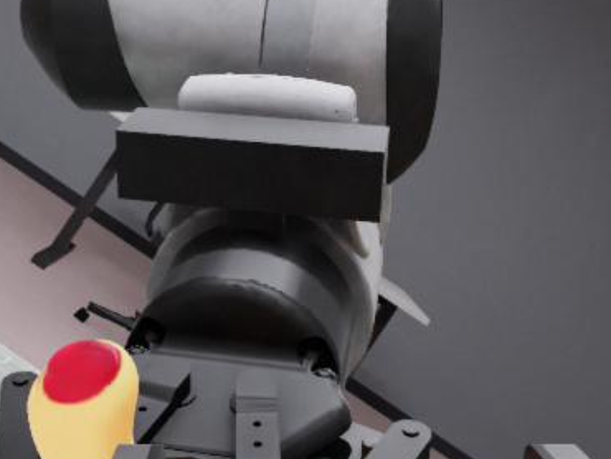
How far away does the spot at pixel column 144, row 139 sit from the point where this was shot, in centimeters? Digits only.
32.9
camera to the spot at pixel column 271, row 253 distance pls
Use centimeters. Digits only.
34.2
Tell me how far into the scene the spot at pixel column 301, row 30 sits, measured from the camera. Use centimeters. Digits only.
38.3
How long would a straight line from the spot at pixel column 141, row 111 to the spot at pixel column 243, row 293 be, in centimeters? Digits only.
7.7
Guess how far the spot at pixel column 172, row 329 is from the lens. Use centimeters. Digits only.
33.0
